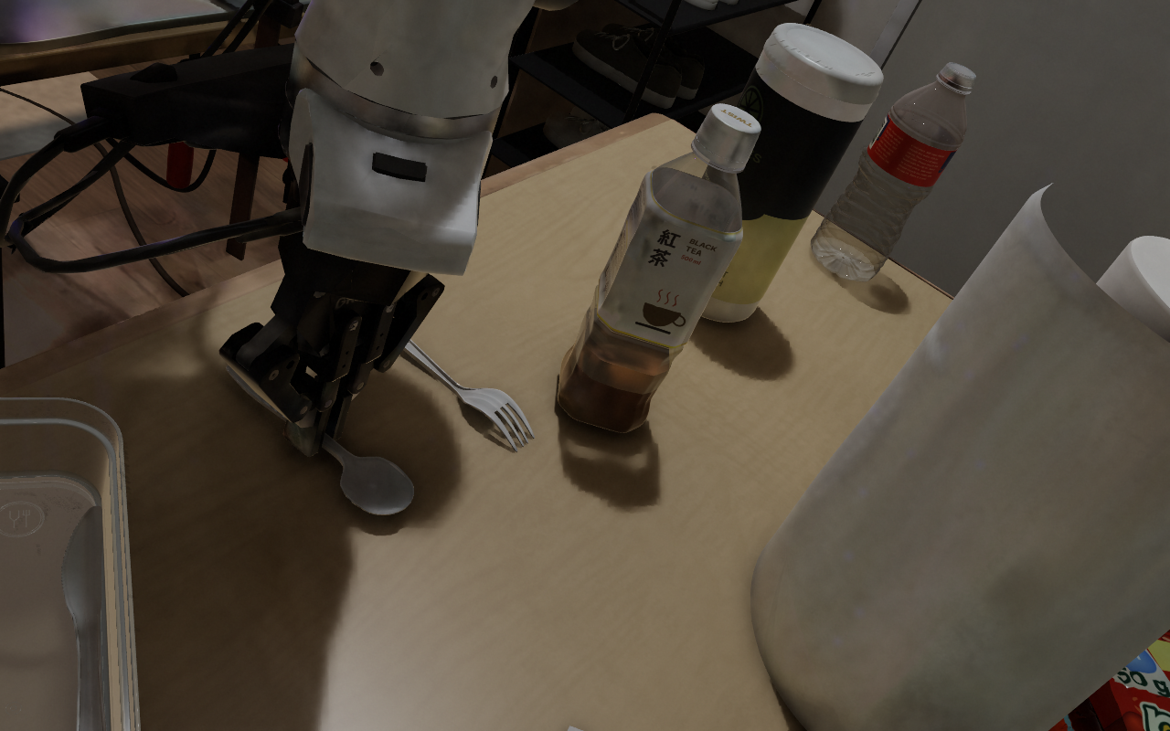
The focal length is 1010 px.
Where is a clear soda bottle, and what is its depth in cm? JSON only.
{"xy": [885, 199], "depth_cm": 86.3}
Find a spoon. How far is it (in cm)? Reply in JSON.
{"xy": [396, 491], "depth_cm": 54.3}
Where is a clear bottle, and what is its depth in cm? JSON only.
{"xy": [643, 292], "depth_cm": 58.0}
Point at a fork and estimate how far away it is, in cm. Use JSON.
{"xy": [491, 399], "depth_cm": 61.6}
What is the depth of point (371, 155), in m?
0.380
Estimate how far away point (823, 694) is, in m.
0.516
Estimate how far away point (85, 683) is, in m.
0.409
